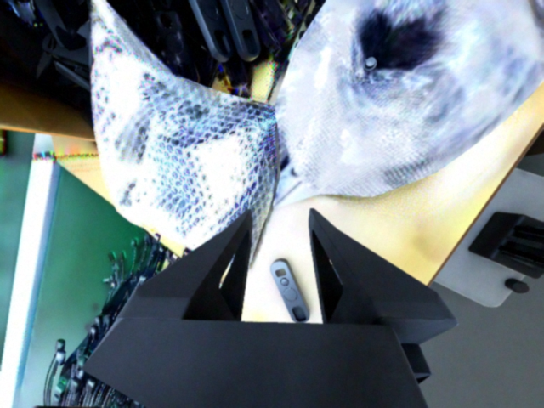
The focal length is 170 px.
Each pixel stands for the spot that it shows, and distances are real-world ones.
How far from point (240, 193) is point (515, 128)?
0.931 feet

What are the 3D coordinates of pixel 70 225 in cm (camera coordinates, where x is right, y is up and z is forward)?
(-48.6, -5.2, 40.0)

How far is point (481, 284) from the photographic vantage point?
58.6 cm

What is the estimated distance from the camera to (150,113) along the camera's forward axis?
0.576 feet

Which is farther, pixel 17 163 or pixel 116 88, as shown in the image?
pixel 17 163

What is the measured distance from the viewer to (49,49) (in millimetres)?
192

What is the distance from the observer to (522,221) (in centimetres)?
48.4

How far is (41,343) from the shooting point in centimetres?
47.7

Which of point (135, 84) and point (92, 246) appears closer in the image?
point (135, 84)

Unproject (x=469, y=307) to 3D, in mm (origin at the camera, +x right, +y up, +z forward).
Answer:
(910, -475, 764)

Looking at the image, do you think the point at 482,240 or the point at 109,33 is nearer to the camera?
the point at 109,33

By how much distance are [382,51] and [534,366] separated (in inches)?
56.62

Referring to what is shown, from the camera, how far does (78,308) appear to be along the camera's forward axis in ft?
1.359

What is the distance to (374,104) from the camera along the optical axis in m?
0.172

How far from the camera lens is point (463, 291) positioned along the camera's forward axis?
1.993ft

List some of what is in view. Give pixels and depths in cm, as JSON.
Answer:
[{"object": "bubble wrap bag", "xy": [189, 161], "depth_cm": 18.8}, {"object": "dark housing", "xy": [248, 50], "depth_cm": 19.4}, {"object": "grey housing", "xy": [291, 297], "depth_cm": 23.0}]

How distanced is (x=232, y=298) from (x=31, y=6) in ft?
1.232

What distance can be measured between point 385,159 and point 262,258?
198 millimetres
